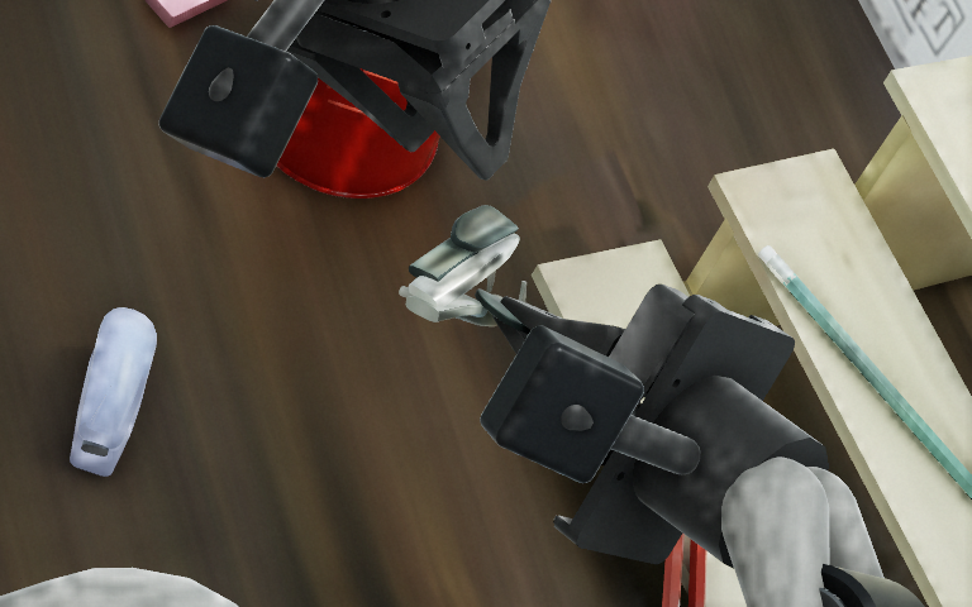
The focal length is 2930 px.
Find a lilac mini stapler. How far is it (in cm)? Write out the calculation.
Pixel: (112, 369)
Endpoints: (91, 472), (134, 310)
Size in the image = sqrt((134 - 91)^2 + (472 - 310)^2) = 168 px
Real size ≈ 7.6 cm
Distance from the camera = focal length * real size / size in the image = 2930 * 7.6 / 168 = 132.5 cm
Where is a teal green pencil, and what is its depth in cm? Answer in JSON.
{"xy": [944, 459], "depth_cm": 129.7}
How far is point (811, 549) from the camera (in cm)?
102.2
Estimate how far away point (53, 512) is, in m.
1.303
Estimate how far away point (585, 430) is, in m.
1.013
